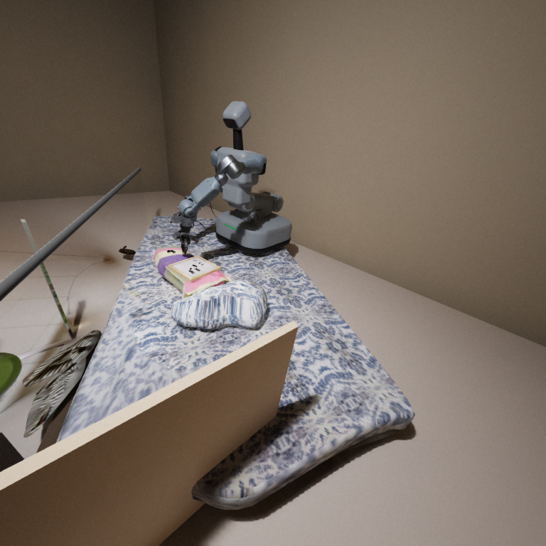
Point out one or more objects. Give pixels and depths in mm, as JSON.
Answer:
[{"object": "wood framed letter board", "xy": [205, 269], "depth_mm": 1448}, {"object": "blue floral pillow", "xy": [246, 298], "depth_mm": 1213}]

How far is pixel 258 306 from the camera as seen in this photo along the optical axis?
1.225 meters

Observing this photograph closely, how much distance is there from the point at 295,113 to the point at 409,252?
182.5 centimetres

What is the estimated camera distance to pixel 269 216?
2167 mm

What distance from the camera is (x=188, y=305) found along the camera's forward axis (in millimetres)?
1147

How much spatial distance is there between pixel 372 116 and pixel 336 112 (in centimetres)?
35.0

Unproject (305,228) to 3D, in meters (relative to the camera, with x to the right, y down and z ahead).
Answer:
(0.390, -0.536, 2.773)

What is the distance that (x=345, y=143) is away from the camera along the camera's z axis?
7.224 ft

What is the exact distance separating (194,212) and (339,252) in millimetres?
1732

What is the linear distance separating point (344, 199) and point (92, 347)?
2.327 m

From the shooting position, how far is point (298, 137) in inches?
96.97

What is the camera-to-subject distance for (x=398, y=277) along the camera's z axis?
2.289 m

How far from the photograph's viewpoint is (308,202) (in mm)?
2636

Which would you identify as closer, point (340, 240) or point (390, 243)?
point (390, 243)

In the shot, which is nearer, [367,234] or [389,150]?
[389,150]

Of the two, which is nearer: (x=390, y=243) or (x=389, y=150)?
(x=389, y=150)

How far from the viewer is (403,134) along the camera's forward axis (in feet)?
6.246

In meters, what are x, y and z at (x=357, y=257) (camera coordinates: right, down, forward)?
(0.911, -0.173, 2.485)
